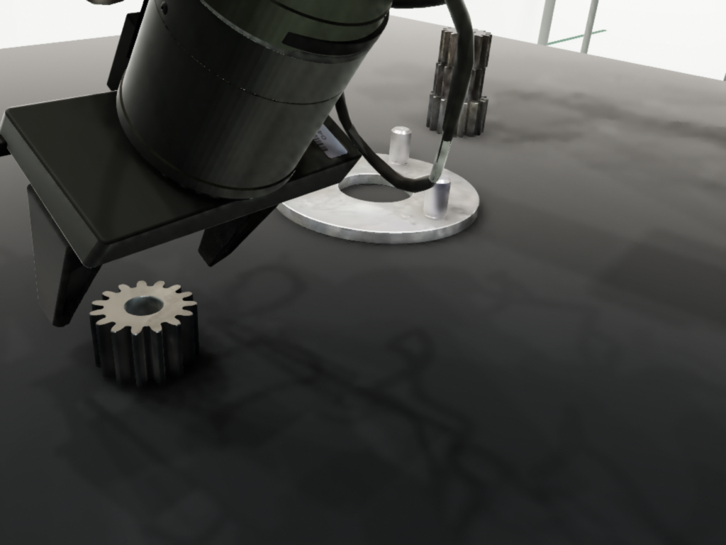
How far back from the lens is the smaller gear at (167, 318)? Answer: That's 278 millimeters.
Please determine whether point (60, 197) is closer to the camera than point (164, 424). True or false? Answer: True.
Point (89, 64) further away than point (151, 509)? True or false? Answer: True.
